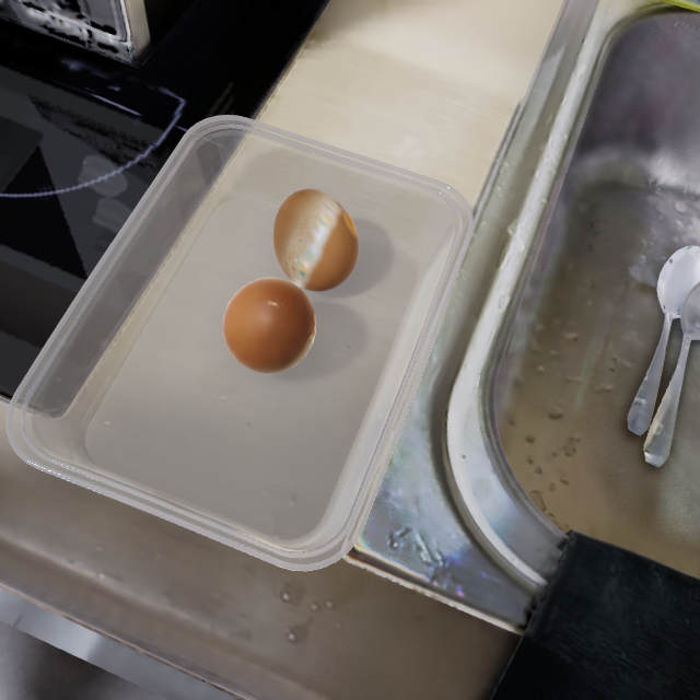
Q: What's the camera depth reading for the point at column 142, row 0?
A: 393 mm.
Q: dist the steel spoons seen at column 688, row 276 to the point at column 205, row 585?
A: 467 mm.
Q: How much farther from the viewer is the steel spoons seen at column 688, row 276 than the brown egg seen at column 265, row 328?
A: 278 mm.
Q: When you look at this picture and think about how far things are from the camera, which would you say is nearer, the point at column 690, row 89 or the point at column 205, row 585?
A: The point at column 205, row 585.
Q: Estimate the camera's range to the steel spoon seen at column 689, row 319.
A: 599 mm.
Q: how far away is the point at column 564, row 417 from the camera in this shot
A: 552 mm.
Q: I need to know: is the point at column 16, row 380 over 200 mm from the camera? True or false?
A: True.
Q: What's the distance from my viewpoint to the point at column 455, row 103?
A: 475 mm.
